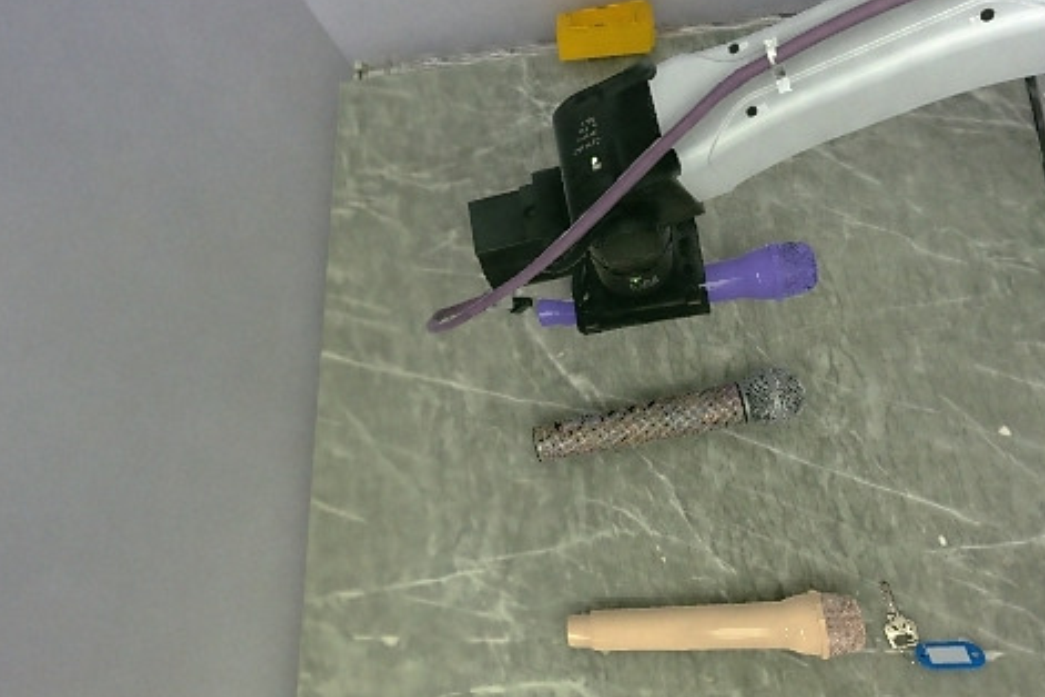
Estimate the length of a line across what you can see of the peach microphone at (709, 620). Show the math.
Physical span ~ 23.3 cm
Endpoints: (568, 615), (864, 626)
Span in pixels = sqrt((864 - 568)**2 + (626 - 615)**2) = 296 px
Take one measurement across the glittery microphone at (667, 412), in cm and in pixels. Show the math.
Physical span ~ 23.7 cm
Endpoints: (532, 434), (804, 391)
Span in pixels = sqrt((804 - 532)**2 + (434 - 391)**2) = 275 px
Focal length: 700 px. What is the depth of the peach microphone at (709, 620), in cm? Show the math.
Distance = focal length * physical span / span in pixels = 700 * 23.3 / 296 = 55.1 cm
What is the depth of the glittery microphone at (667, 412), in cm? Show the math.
Distance = focal length * physical span / span in pixels = 700 * 23.7 / 275 = 60.3 cm
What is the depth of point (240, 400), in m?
0.603
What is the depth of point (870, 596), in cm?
57.6
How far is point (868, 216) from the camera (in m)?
0.658
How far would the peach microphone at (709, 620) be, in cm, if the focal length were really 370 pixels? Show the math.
Distance = focal length * physical span / span in pixels = 370 * 23.3 / 296 = 29.1 cm
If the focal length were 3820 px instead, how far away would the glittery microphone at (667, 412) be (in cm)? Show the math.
Distance = focal length * physical span / span in pixels = 3820 * 23.7 / 275 = 329.2 cm
